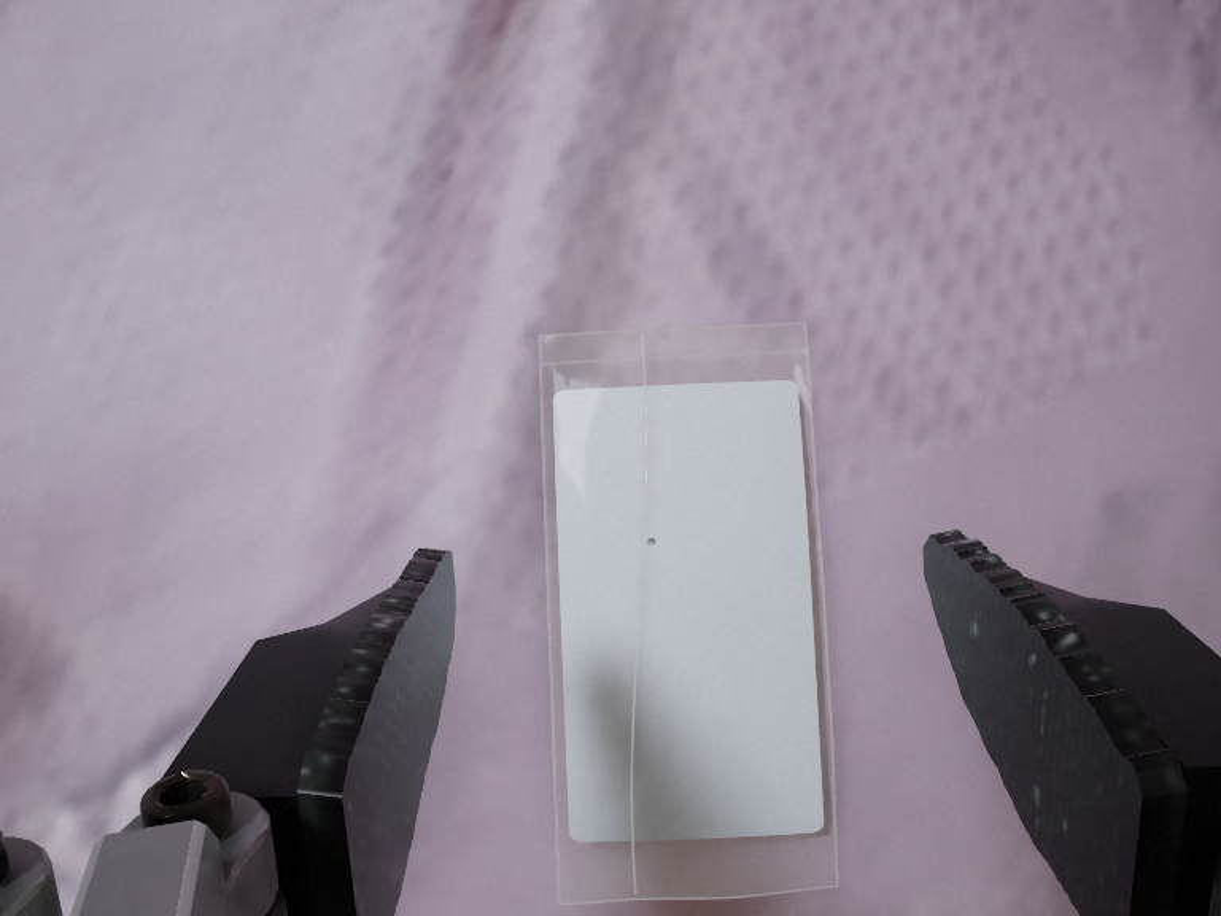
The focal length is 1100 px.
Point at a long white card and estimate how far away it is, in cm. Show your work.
Position in the image: (676, 776)
Edge pixels: (677, 327), (698, 899)
Size in the image = √((698 - 677)² + (899 - 327)²) = 572 px
Real size ≈ 9.0 cm
Depth = focal length · real size / size in the image = 1100 · 9.0 / 572 = 17.3 cm
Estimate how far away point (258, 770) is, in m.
0.081
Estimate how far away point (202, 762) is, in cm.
8.2
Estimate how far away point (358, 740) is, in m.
0.082
